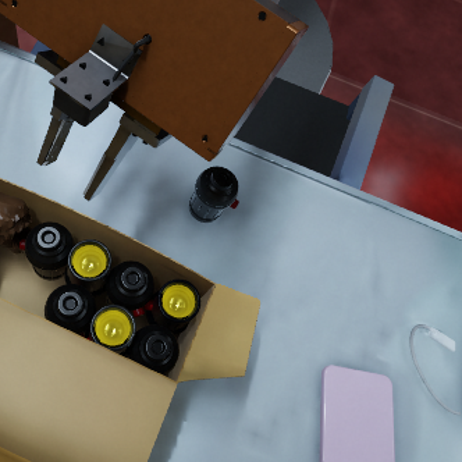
Q1. Could you tell me the width of the small black cylinder located at (216, 196)?
A. 4.3 cm
B. 9.2 cm
C. 2.0 cm
D. 0.9 cm
A1. A.

Q2. Calculate the distance from the packed cylinder located at (95, 267) to the brown packing paper located at (3, 220).
A. 12.3 cm
B. 8.0 cm
C. 5.2 cm
A2. B.

Q3. Which of these two is further from the camera: the small black cylinder located at (216, 196), the brown packing paper located at (3, 220)?
A. the small black cylinder
B. the brown packing paper
A3. A.

